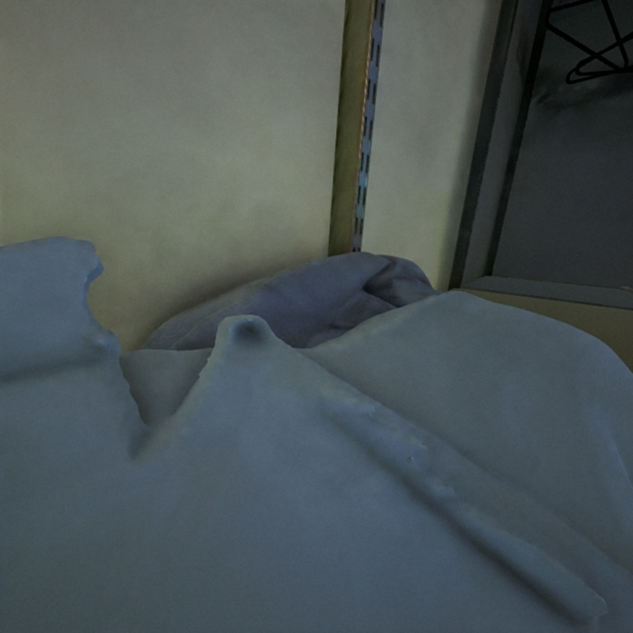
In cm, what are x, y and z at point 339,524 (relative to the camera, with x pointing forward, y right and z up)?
(5.1, 0.4, -3.8)

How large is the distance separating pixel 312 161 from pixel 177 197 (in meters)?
0.147

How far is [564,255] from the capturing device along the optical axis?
44.08 inches

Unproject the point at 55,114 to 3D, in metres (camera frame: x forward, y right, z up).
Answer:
(0.135, -0.127, 0.098)

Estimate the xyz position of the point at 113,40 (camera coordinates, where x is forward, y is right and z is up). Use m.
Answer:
(0.146, -0.106, 0.144)

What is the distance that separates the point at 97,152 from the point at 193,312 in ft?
0.321

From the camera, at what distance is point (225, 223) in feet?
0.714

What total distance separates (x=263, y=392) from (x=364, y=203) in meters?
0.285

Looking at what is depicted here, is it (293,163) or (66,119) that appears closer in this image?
(66,119)

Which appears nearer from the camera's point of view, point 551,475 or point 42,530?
point 42,530

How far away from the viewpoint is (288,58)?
23.1cm

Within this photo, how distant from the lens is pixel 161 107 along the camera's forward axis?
169 millimetres

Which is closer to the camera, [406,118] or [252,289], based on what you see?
[252,289]

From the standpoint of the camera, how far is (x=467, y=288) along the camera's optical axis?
783mm

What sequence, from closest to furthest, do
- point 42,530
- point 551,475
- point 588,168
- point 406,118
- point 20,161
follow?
point 42,530 < point 551,475 < point 20,161 < point 406,118 < point 588,168

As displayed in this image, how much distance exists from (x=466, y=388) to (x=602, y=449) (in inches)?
1.78

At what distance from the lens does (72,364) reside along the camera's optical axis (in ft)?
0.236

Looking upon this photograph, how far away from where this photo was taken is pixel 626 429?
121mm

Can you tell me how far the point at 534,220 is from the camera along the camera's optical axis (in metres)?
1.158

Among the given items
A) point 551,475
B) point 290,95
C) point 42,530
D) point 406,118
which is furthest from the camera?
point 406,118

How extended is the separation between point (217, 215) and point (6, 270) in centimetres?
15.1

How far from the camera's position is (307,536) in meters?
0.049

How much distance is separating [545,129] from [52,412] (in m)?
1.592
